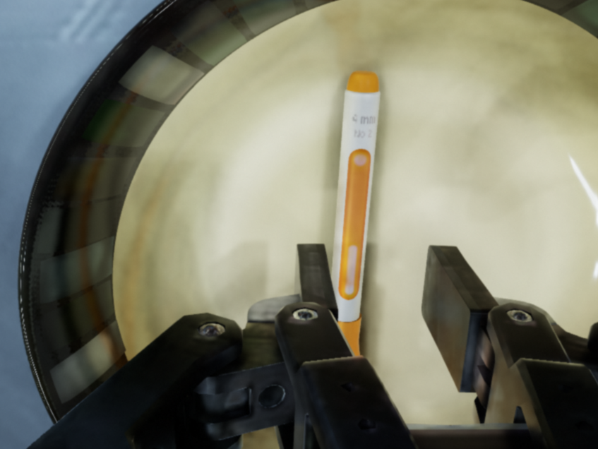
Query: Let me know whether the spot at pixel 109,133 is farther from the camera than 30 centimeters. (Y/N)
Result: N
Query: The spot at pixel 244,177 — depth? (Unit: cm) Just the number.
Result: 18.9
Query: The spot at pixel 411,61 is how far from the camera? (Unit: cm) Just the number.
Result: 17.6
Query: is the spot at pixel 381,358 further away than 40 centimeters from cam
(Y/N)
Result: N
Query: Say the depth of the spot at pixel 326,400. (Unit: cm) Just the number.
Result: 9.2
